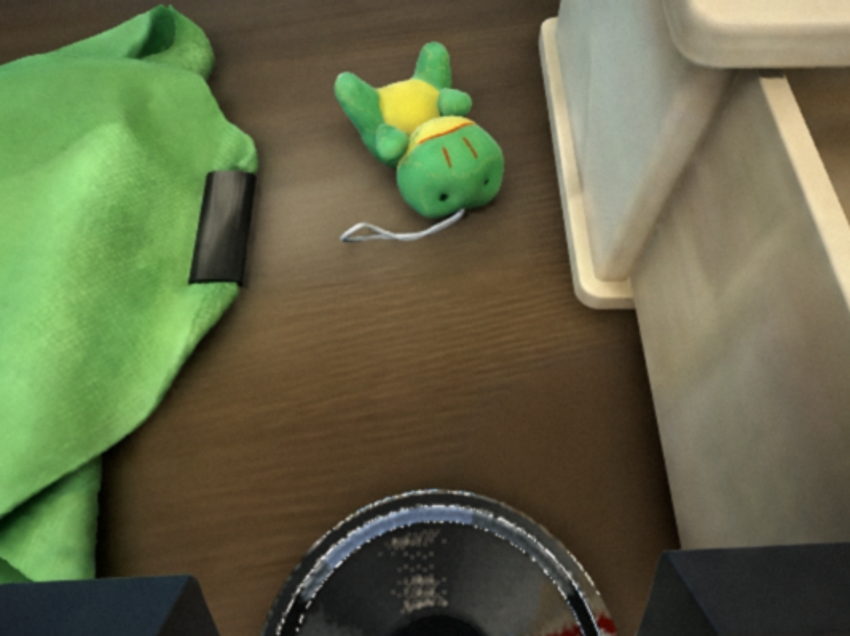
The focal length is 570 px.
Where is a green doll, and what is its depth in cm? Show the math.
Pixel: (401, 120)
Edge pixels: (417, 62), (423, 237)
Size in the image = √((423 − 417)² + (237 − 62)²) = 175 px
Actual size ≈ 7.1 cm
Distance = focal length × actual size ÷ size in the image = 570 × 7.1 ÷ 175 = 23.1 cm
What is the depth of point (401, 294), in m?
0.206
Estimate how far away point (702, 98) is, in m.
0.128
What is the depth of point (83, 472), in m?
0.166
